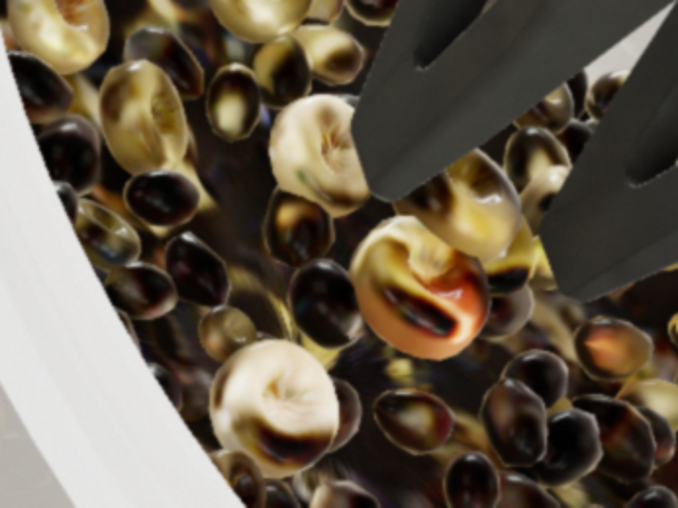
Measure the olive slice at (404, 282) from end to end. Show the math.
True span: about 1.7 cm
Edges: (356, 251), (479, 330)
Span in pixels = sqrt((479 - 356)^2 + (330 - 251)^2) = 146 px
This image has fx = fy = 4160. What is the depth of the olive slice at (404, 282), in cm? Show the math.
Distance from the camera = focal length * true span / span in pixels = 4160 * 1.7 / 146 = 48.4 cm
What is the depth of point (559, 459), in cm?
50.3
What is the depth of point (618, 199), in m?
0.50
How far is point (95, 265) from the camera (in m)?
0.48
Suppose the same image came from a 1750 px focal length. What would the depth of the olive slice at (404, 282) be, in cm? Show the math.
Distance from the camera = focal length * true span / span in pixels = 1750 * 1.7 / 146 = 20.4 cm
